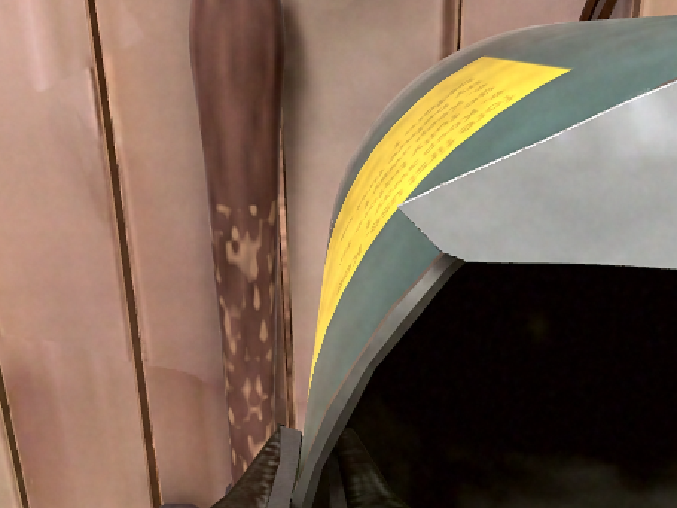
Operator: From the spot at pixel x=112, y=203, how far is the spot at pixel x=552, y=376, in cm? Tell me briefly.
Robot: 22.1 cm
Operator: From the spot at pixel x=191, y=367, how far is the spot at pixel x=659, y=243, in cm? Tell me briefly.
Robot: 35.2 cm
Operator: From the spot at pixel x=566, y=292, how far is the spot at pixel x=584, y=478, in cm? Tell me briefly.
Robot: 7.0 cm
Operator: Let me know the depth of the spot at pixel x=584, y=478. I need it in cm. Tell me briefly.
Robot: 29.4 cm from the camera.
